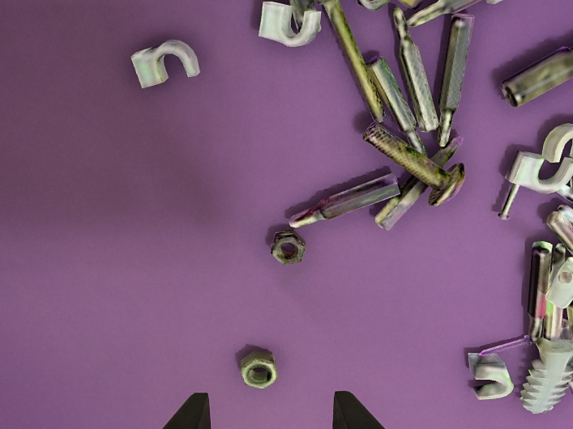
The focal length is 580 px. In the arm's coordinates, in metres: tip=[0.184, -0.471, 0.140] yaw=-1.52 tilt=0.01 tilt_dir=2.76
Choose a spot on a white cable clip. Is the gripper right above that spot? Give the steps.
White cable clip: at (269, 28)
Spot straight below the gripper: (269, 275)
Offset right in the picture ≈ 0.000 m
Offset up in the picture ≈ 0.066 m
Picture right, in the arm's axes = (cos(yaw), sin(yaw)) = (cos(-1.52), sin(-1.52)) = (0.051, -0.999)
Picture up, in the arm's axes = (-sin(yaw), cos(yaw)) = (0.999, 0.051)
Move = offset right * picture right + offset up * picture up = 0.000 * (0.051, -0.999) + 0.066 * (0.999, 0.051) = (0.066, 0.003) m
New position = tip + move = (0.184, -0.471) + (0.066, 0.003) = (0.250, -0.468) m
Distance to move = sqrt(0.066^2 + 0.003^2) = 0.066 m
Lined up (within 0.02 m)? 0.066 >= 0.02, so no
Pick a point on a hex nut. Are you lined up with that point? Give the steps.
Hex nut: at (295, 256)
Spot straight below the gripper: (269, 275)
Offset right in the picture ≈ 0.006 m
Offset up in the picture ≈ 0.009 m
Picture right, in the arm's axes = (cos(yaw), sin(yaw)) = (cos(-1.52), sin(-1.52)) = (0.051, -0.999)
Picture up, in the arm's axes = (-sin(yaw), cos(yaw)) = (0.999, 0.051)
Move = offset right * picture right + offset up * picture up = 0.006 * (0.051, -0.999) + 0.009 * (0.999, 0.051) = (0.009, -0.006) m
New position = tip + move = (0.184, -0.471) + (0.009, -0.006) = (0.193, -0.477) m
Distance to move = sqrt(0.009^2 + (-0.006)^2) = 0.011 m
Lined up (within 0.02 m)? 0.011 < 0.02, so yes
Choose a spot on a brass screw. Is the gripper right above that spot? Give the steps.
Brass screw: at (381, 116)
Spot straight below the gripper: (269, 275)
Offset right in the picture ≈ 0.027 m
Offset up in the picture ≈ 0.046 m
Picture right, in the arm's axes = (cos(yaw), sin(yaw)) = (cos(-1.52), sin(-1.52)) = (0.051, -0.999)
Picture up, in the arm's axes = (-sin(yaw), cos(yaw)) = (0.999, 0.051)
Move = offset right * picture right + offset up * picture up = 0.027 * (0.051, -0.999) + 0.046 * (0.999, 0.051) = (0.047, -0.025) m
New position = tip + move = (0.184, -0.471) + (0.047, -0.025) = (0.231, -0.496) m
Distance to move = sqrt(0.047^2 + (-0.025)^2) = 0.053 m
Lined up (within 0.02 m)? 0.053 >= 0.02, so no
